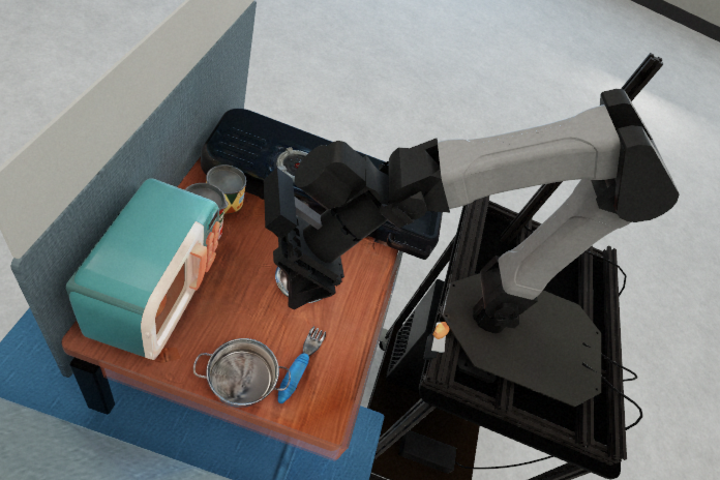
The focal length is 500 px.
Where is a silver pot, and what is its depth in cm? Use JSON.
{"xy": [242, 380], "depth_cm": 72.2}
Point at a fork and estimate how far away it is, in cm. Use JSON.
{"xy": [295, 373], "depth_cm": 73.4}
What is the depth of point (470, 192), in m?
0.554
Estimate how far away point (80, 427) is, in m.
0.576
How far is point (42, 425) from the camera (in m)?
0.556
